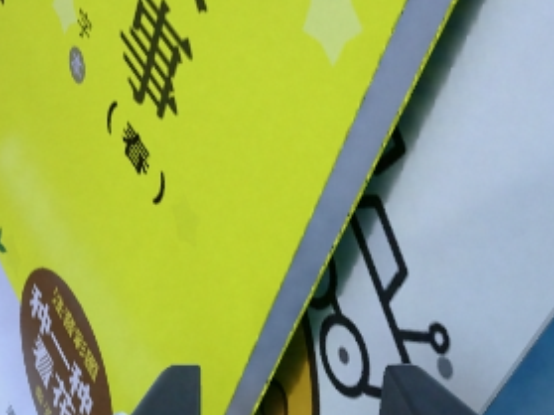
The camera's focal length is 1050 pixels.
What's the depth to the spot at (130, 245)? Report lengths in inches. No need to be exact.
=> Around 5 inches.
Camera distance of the spot at (118, 306)? Report lengths in inches. No need to be exact.
=> Around 5 inches.
How far apart, point to point, are the spot at (211, 40) and the spot at (382, 60)? Report lengths in inches. No need to be exact.
=> Around 1 inch.
What's nearer the camera in this picture, the spot at (543, 171) or the spot at (130, 263)?
=> The spot at (543, 171).
Estimate the camera's range to the spot at (284, 239). Report lengths in inches. No need to be exact.
=> Around 4 inches.
